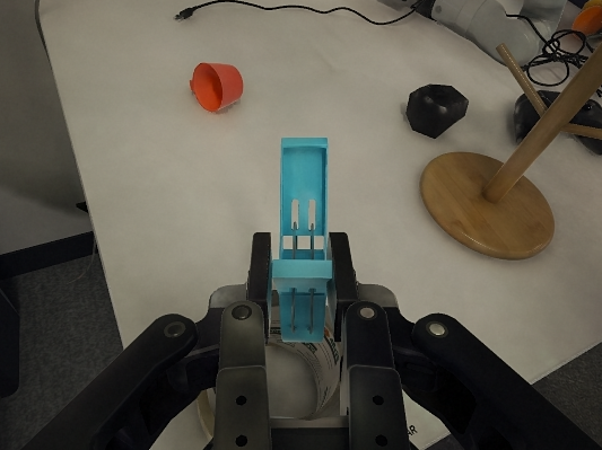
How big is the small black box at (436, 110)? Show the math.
Real span: about 6.7 cm
Edges: (419, 88), (450, 127)
Span in pixels = sqrt((450 - 419)^2 + (127 - 88)^2) = 50 px
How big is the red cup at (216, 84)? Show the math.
Real span: about 5.9 cm
Edges: (216, 63), (216, 110)
Span in pixels = 110 - 63 = 47 px
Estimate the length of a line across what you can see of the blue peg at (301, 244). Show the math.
Real span: about 10.6 cm
Edges: (301, 137), (301, 341)
Span in pixels = 341 - 137 = 204 px
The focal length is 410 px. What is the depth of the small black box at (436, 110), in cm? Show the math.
Depth = focal length * real span / span in pixels = 410 * 6.7 / 50 = 54.9 cm
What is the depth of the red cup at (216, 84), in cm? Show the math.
Depth = focal length * real span / span in pixels = 410 * 5.9 / 47 = 51.5 cm
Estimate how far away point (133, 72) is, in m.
0.55
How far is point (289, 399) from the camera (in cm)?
33.0
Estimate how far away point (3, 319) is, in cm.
93.7
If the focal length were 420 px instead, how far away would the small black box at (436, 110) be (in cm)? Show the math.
Depth = focal length * real span / span in pixels = 420 * 6.7 / 50 = 56.3 cm
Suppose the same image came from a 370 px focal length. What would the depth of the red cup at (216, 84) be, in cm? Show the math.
Depth = focal length * real span / span in pixels = 370 * 5.9 / 47 = 46.4 cm
